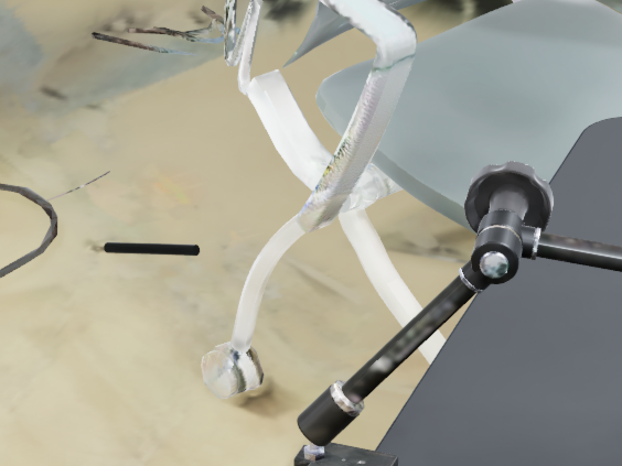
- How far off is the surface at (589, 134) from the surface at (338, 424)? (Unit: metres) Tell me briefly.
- 0.70 metres
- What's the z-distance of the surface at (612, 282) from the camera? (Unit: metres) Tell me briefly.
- Approximately 3.62 metres.
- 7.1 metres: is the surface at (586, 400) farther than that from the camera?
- no
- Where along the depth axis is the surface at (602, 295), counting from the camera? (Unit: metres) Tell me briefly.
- Maybe 3.60 metres.
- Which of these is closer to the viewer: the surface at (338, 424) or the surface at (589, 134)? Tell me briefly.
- It's the surface at (338, 424).
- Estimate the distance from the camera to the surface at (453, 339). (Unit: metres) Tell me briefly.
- The camera is 3.53 metres from the surface at (453, 339).
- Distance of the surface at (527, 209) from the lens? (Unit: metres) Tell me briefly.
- Close to 3.27 metres.
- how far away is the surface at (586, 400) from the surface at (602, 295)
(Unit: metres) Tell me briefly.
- 0.18 metres or so.
